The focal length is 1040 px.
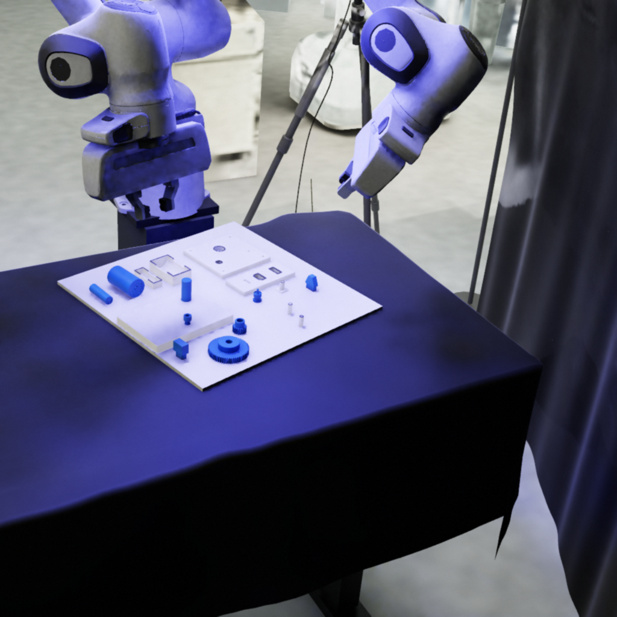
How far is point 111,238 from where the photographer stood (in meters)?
3.443

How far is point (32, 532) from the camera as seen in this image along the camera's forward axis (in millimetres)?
1259

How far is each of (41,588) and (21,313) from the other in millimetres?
493

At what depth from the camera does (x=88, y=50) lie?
1374mm

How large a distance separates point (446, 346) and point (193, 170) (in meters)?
0.487

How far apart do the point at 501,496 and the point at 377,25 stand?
791 mm

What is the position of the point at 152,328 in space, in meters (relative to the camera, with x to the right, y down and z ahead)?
(-0.239, 0.030, 1.592)

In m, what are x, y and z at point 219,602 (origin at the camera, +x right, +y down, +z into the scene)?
(-0.129, 0.426, 1.503)

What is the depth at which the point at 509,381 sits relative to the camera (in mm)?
1593

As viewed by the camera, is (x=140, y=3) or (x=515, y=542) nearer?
(x=140, y=3)

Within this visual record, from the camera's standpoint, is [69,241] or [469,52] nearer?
[469,52]

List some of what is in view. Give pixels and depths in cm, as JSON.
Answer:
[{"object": "large blue cylinder", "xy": [137, 285], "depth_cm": 168.2}, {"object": "light stand", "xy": [304, 101], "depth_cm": 276.5}]

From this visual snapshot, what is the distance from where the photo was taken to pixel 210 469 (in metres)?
1.361

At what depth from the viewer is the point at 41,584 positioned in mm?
1299

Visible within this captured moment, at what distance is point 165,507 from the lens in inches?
53.32

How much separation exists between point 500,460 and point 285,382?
0.400m

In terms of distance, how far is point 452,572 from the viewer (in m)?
2.256

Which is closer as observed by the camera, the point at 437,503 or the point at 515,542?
the point at 437,503
